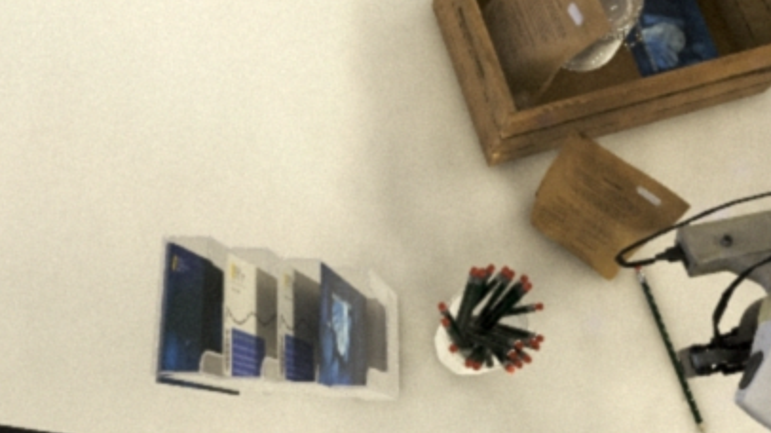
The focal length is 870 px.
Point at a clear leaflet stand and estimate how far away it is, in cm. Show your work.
Location: (386, 375)
Endpoints: (273, 394), (285, 258)
Span in the image = sqrt((285 - 273)^2 + (394 - 258)^2) = 137 px
True span ≈ 12.5 cm
Depth = focal length * true span / span in the image = 870 * 12.5 / 137 = 79.4 cm
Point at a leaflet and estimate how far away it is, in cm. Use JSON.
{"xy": [344, 306], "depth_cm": 83.7}
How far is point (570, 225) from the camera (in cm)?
92.2
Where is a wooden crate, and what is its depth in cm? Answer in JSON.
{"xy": [768, 23], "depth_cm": 98.5}
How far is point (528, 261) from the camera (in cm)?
96.0
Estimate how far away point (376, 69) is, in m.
1.03
